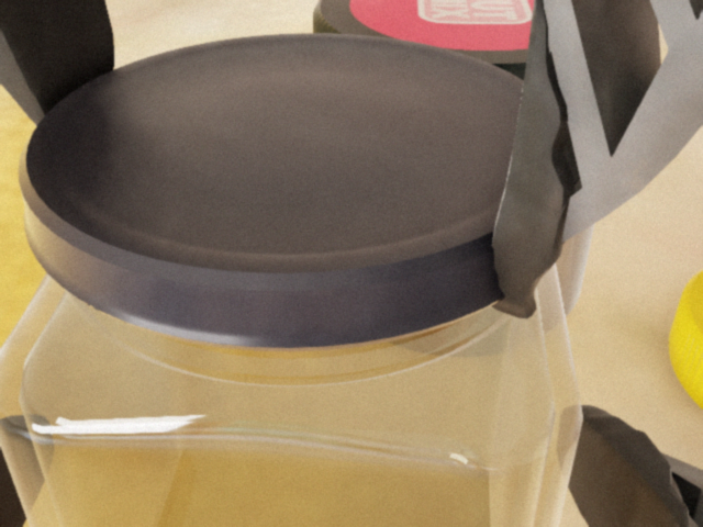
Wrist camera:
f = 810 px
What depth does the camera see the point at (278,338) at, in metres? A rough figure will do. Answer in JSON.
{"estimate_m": 0.08}
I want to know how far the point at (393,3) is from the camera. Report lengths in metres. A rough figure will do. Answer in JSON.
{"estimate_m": 0.20}
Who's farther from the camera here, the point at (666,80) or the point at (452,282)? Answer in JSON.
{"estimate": "point at (452,282)"}
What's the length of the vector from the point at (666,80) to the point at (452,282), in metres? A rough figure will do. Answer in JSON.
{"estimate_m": 0.03}
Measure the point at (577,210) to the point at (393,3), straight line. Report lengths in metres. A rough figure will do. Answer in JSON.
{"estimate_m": 0.14}
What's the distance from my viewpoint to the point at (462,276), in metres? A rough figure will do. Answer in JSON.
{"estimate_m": 0.08}
